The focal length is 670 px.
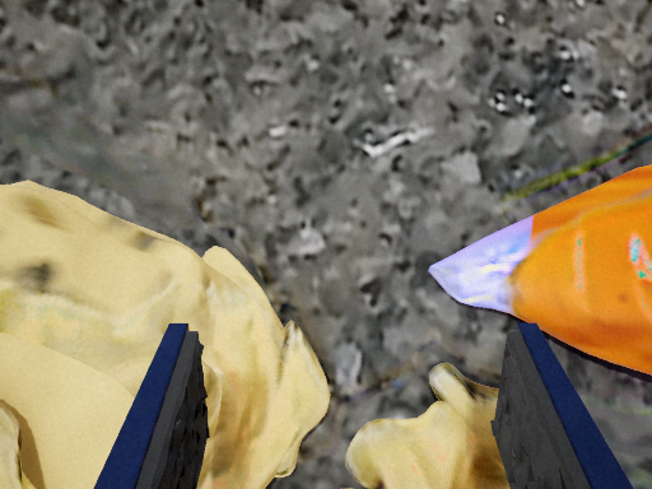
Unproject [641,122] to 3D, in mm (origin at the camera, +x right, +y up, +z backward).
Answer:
(107, 41, -226)

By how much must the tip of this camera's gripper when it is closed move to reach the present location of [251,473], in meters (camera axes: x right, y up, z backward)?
(-0.025, -0.034, -0.046)

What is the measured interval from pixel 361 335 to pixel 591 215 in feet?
0.263

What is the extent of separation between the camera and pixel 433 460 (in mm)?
183

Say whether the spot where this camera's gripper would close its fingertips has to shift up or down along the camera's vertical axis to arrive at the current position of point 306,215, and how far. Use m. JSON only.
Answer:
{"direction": "up", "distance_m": 0.037}

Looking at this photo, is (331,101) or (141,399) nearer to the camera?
(141,399)

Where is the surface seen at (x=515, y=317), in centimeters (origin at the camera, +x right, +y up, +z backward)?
(5.9, -2.3, -20.9)

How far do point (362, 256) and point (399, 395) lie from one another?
0.152ft

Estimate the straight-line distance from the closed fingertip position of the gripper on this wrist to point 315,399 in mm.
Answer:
69

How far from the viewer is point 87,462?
0.149 metres

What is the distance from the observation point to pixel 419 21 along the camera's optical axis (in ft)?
0.810

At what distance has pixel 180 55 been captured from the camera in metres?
0.252

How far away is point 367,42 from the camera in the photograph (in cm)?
24.6

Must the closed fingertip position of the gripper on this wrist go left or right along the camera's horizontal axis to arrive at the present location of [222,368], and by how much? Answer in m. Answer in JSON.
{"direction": "left", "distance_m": 0.033}

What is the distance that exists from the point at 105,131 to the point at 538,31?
0.162m

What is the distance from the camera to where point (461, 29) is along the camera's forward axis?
24.4cm

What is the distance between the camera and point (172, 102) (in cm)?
24.6

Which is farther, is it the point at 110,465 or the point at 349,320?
the point at 349,320

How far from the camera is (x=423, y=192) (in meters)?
0.225

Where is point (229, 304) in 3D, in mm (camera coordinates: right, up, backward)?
(-29, -18, -199)

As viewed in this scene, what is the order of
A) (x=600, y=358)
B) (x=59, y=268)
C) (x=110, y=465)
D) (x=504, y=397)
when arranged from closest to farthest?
1. (x=110, y=465)
2. (x=504, y=397)
3. (x=59, y=268)
4. (x=600, y=358)

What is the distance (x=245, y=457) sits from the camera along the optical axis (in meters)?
0.176

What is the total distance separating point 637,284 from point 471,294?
0.154 ft

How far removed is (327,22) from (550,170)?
0.324ft

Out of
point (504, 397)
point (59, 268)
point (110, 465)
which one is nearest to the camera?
point (110, 465)

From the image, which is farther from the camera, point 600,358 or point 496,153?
point 496,153

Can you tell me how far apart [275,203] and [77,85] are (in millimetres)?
92
